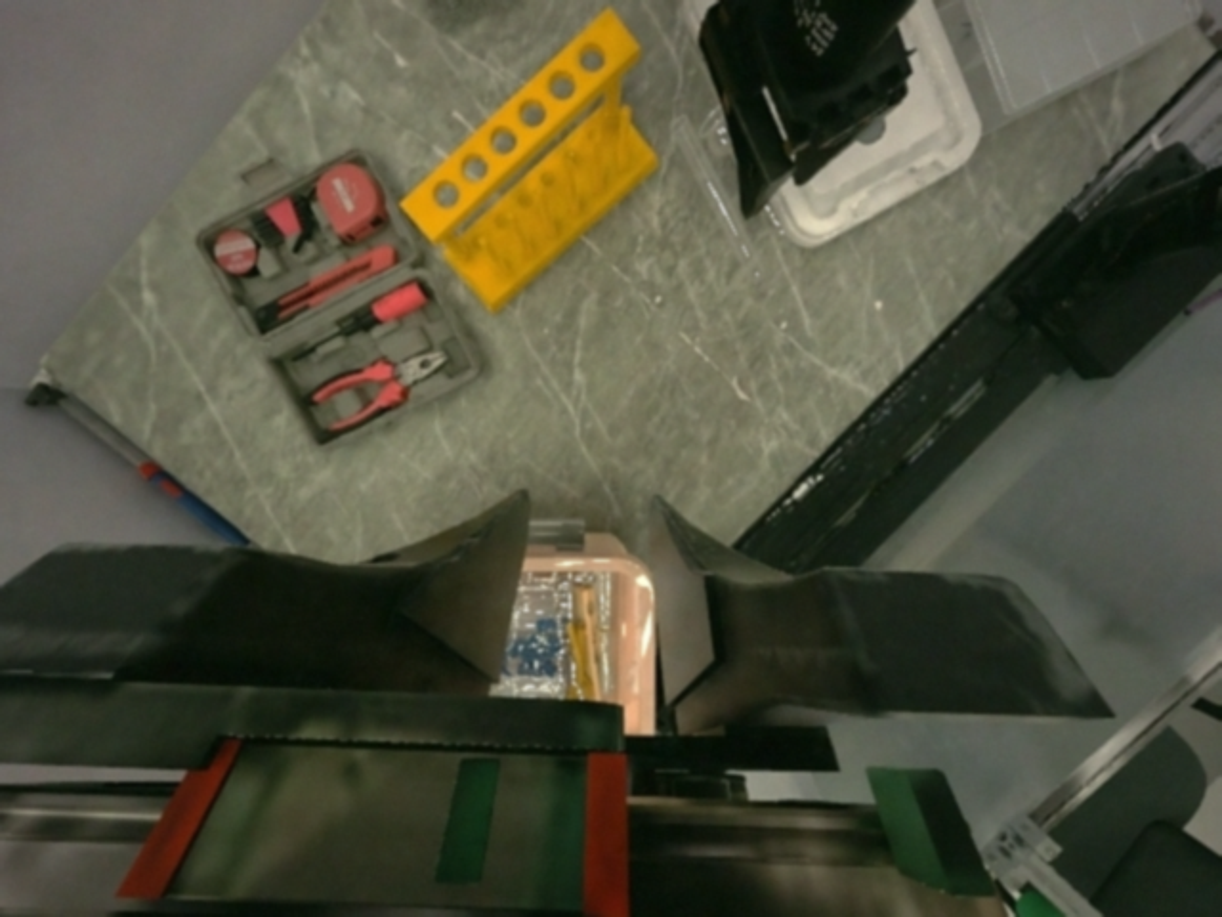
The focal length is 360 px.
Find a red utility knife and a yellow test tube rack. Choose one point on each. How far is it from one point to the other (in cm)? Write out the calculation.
Red utility knife: pixel (266, 314), depth ≈ 36.8 cm
Yellow test tube rack: pixel (503, 268), depth ≈ 35.1 cm
Gap in the image plane ≈ 25.3 cm
Depth gap = 36.8 - 35.1 = 1.7 cm
Total distance = √(gap in the image plane² + depth gap²) = √(25.3² + 1.7²) = 25.4 cm
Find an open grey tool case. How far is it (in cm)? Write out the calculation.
Pixel: (268, 188)
Edges: (246, 332), (419, 243)
Span in the image = √((419 - 246)² + (332 - 243)²) = 195 px
Physical span ≈ 20.3 cm
Distance from the camera = focal length × physical span / span in the image = 360 × 20.3 / 195 = 37.5 cm
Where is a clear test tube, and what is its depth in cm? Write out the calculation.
Pixel: (720, 203)
Edges: (676, 118), (759, 280)
Span in the image = √((759 - 676)² + (280 - 118)²) = 182 px
Physical span ≈ 18.1 cm
Distance from the camera = focal length × physical span / span in the image = 360 × 18.1 / 182 = 35.8 cm
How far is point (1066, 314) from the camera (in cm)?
36.9
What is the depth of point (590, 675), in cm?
39.9
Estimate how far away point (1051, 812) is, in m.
0.47
